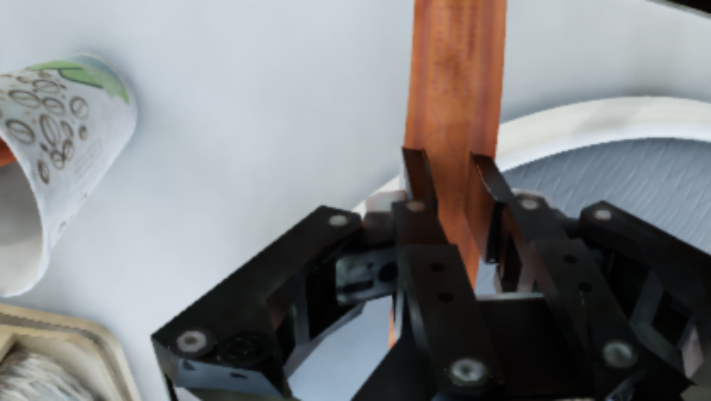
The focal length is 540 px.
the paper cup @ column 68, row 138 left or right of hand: Left.
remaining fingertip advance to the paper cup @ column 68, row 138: 2.6 cm.
